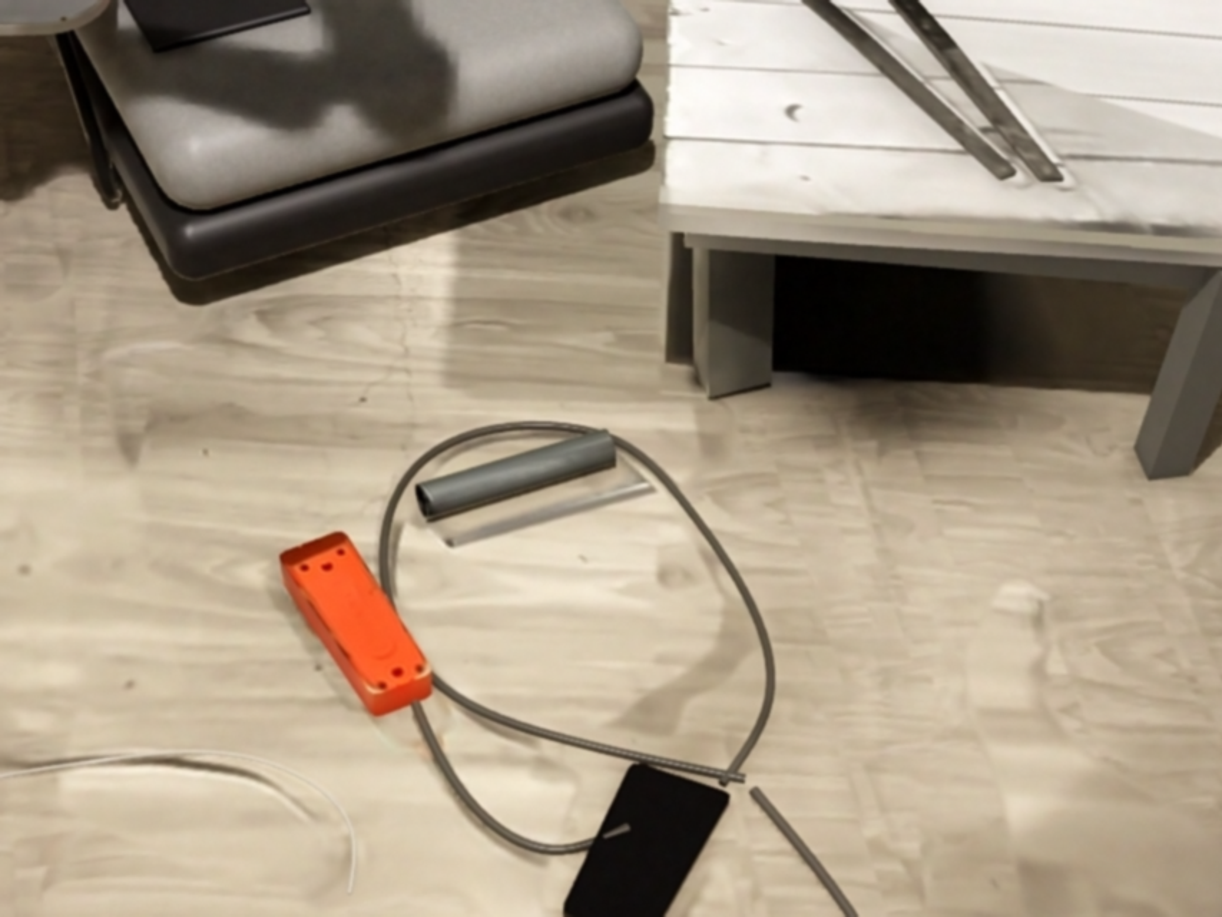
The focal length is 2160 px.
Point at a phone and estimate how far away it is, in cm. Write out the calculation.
Position in the image: (618, 879)
Edges: (597, 831), (688, 875)
Size in pixels = √((688 − 597)² + (875 − 831)²) = 101 px
True size ≈ 7.9 cm
Distance = focal length × true size ÷ size in pixels = 2160 × 7.9 ÷ 101 = 169.0 cm
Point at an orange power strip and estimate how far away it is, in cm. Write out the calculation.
Position in the image: (347, 629)
Edges: (323, 644), (389, 603)
Size in pixels = √((389 − 323)² + (644 − 603)²) = 78 px
True size ≈ 6.3 cm
Distance = focal length × true size ÷ size in pixels = 2160 × 6.3 ÷ 78 = 174.5 cm
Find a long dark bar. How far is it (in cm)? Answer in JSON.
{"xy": [1002, 174], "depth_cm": 176.9}
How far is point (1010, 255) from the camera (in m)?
1.790
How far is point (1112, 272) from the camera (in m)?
1.802
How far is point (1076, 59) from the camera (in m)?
1.884
